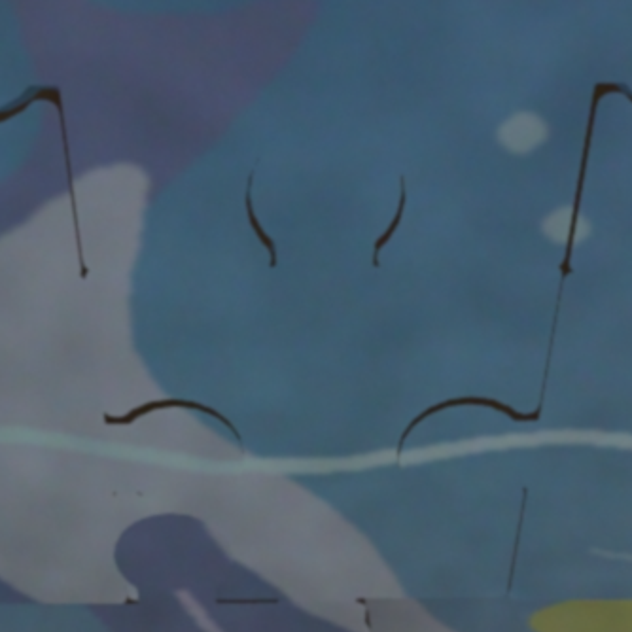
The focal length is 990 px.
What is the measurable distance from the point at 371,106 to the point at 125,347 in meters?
0.030

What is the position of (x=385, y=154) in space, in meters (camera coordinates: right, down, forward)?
(0.005, -0.012, 0.078)

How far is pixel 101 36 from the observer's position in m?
0.072

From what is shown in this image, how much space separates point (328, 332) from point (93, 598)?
0.133 ft

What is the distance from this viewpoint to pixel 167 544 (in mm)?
98

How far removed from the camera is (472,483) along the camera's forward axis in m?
0.095

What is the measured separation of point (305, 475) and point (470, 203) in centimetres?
3.1

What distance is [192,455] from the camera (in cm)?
9.2

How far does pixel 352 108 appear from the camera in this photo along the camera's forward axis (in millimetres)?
76

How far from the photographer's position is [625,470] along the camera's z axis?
0.312ft

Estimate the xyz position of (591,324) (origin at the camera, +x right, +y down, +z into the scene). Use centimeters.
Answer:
(2.4, 0.1, 8.6)

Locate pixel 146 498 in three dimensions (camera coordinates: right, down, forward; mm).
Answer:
(-16, 18, 95)

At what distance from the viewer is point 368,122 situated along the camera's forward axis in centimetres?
7.6

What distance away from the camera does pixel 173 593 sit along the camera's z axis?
102 millimetres

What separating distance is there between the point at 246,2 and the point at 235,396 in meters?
0.034

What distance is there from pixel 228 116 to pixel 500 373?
0.033 m

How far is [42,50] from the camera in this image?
0.073m
